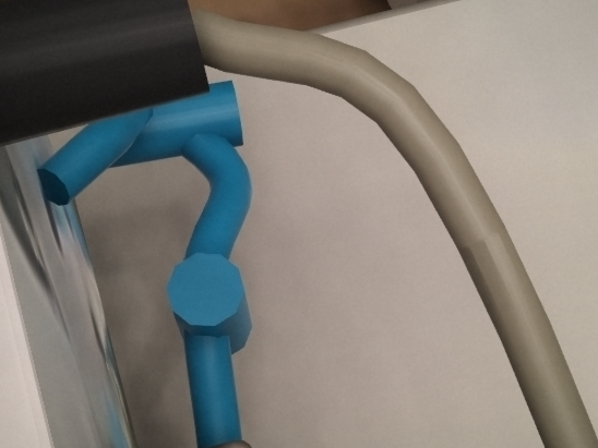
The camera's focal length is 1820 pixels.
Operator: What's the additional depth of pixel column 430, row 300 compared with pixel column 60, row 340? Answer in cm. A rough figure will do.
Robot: Approximately 12 cm
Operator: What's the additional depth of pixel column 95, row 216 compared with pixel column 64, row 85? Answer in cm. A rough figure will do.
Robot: Approximately 18 cm
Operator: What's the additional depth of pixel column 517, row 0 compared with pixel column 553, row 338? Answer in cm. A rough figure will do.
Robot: Approximately 19 cm
